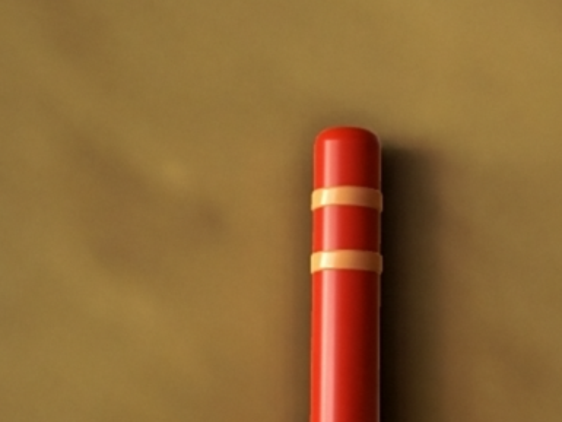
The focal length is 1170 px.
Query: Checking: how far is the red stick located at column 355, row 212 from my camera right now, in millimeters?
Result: Its depth is about 122mm.
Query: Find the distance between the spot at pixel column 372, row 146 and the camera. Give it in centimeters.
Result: 12.5cm.
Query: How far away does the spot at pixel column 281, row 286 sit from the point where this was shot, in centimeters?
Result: 12.9cm from the camera.
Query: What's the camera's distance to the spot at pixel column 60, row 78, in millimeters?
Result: Somewhere near 136mm.
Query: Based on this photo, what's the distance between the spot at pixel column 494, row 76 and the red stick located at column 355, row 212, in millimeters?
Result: Best guess: 24mm.
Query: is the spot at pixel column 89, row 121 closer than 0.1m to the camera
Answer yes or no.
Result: no
